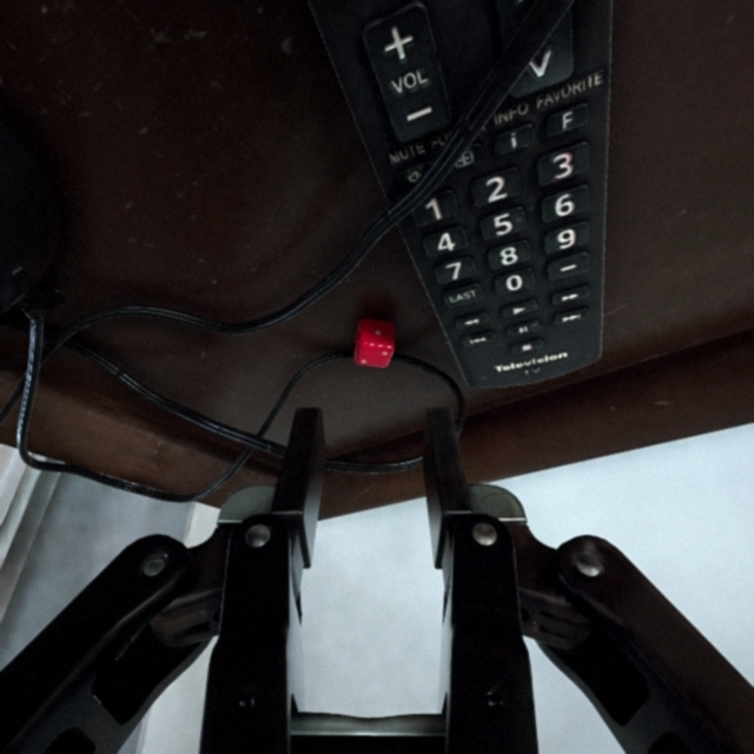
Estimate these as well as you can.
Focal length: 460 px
### In 3D, how far are the fingertips from point 272,59 in inches? No need to be exact. Answer in JSON.
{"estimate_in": 4}

### In image terms, is point 166,414 left of the end effector? Answer in JSON.
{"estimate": true}

### Point 629,232: still ahead of the fingertips after they advance 0.89 inches in the direction they face? Answer in JSON.
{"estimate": true}

### How far ahead, along the approach direction, is point 166,414 from the gripper fingers in inches? No need to be exact. Answer in JSON.
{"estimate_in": 4}

